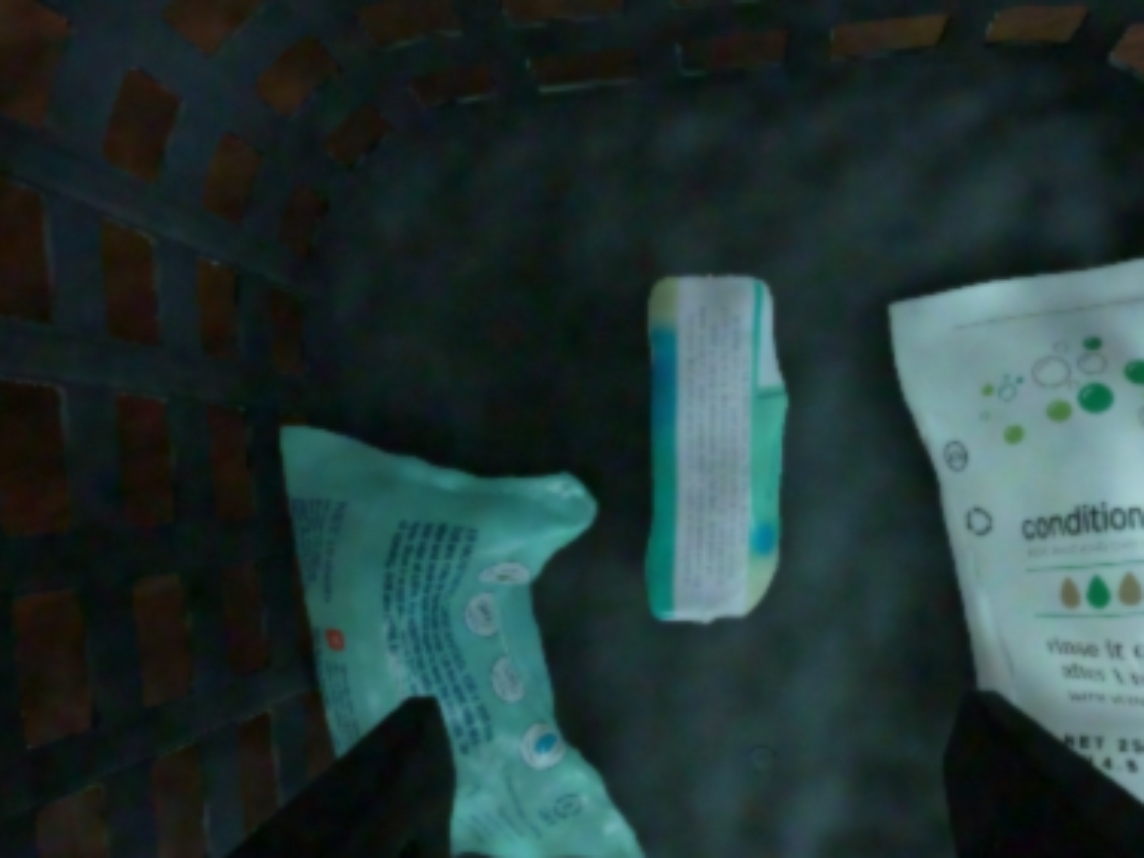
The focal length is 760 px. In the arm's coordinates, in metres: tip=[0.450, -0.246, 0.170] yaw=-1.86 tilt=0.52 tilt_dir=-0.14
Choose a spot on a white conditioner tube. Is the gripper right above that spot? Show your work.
White conditioner tube: pixel (1078, 546)
Spot straight below the gripper: (720, 606)
Gap right in the picture ≈ 0.080 m
Gap up in the picture ≈ 0.015 m
Picture right, in the arm's axes = (cos(yaw), sin(yaw)) = (cos(-1.86), sin(-1.86)) = (-0.285, -0.958)
Picture up, in the arm's axes = (-sin(yaw), cos(yaw)) = (0.958, -0.285)
Move = gap right × picture right + gap up × picture up = 0.080 × (-0.285, -0.958) + 0.015 × (0.958, -0.285) = (-0.008, -0.081) m
New position = tip + move = (0.450, -0.246) + (-0.008, -0.081) = (0.442, -0.327) m
Length of the move = √((-0.008)² + (-0.081)²) = 0.081 m
Lined up (within 0.02 m)? 0.081 ≥ 0.02, so no
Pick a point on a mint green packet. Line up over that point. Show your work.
Mint green packet: pixel (415, 558)
Spot straight below the gripper: (720, 606)
Gap right in the picture ≈ -0.066 m
Gap up in the picture ≈ 0.014 m
Picture right, in the arm's axes = (cos(yaw), sin(yaw)) = (cos(-1.86), sin(-1.86)) = (-0.285, -0.958)
Picture up, in the arm's axes = (-sin(yaw), cos(yaw)) = (0.958, -0.285)
Move = gap right × picture right + gap up × picture up = -0.066 × (-0.285, -0.958) + 0.014 × (0.958, -0.285) = (0.032, 0.059) m
New position = tip + move = (0.450, -0.246) + (0.032, 0.059) = (0.482, -0.187) m
Length of the move = √(0.032² + 0.059²) = 0.067 m
Lined up before moving (within 0.02 m)? 0.067 ≥ 0.02, so no
